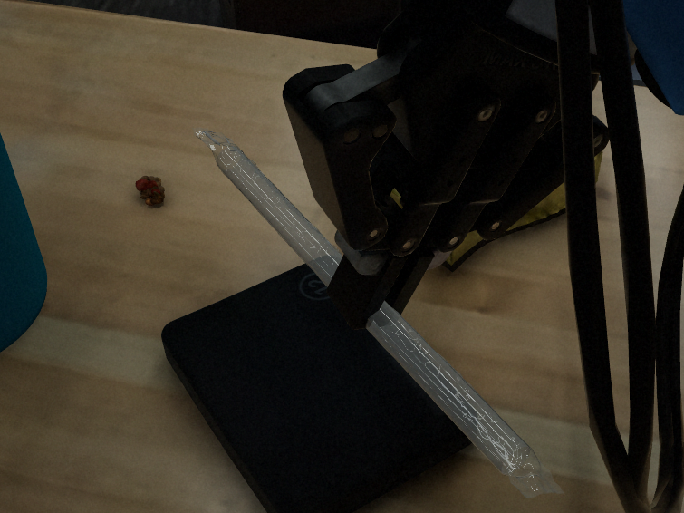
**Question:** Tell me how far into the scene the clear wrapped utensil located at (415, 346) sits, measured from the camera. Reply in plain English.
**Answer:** The depth is 342 millimetres.

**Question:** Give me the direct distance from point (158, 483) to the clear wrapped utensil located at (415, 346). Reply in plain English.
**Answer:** About 127 millimetres apart.

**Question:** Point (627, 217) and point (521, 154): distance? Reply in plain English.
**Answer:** Estimated: 167 millimetres.

